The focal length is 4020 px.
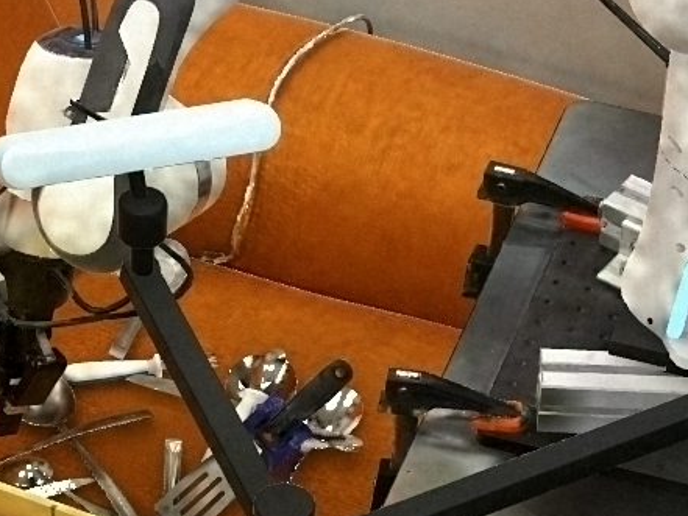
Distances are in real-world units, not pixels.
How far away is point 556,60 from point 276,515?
1468 millimetres

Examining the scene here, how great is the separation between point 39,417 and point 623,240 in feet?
2.00

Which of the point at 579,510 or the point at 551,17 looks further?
the point at 551,17

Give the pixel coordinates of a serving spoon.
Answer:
[61,437]

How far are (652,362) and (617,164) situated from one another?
32.1 centimetres

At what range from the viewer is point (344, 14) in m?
3.76

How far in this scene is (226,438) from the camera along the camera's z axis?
2.33 m

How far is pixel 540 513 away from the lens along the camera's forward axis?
2923mm

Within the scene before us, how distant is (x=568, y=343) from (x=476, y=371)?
74mm

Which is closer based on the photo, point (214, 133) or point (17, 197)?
point (214, 133)

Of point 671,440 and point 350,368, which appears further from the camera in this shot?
point 350,368

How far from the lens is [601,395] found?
294.9cm

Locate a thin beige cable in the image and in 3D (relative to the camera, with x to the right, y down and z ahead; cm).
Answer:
[209,256], at (-12.2, -0.1, 365.5)

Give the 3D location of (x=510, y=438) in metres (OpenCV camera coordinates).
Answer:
(0.123, 0.134, 2.967)

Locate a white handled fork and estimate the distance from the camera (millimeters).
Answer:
(86, 376), 3492 millimeters

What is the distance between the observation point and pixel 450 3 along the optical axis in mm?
3704

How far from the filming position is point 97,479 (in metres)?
3.38

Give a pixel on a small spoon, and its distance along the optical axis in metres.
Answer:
(28, 465), 3.401 metres

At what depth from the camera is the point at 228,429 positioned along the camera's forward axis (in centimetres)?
233.4

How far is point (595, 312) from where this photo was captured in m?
3.08

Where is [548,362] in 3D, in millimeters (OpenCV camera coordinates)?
(151, 77, 2966)
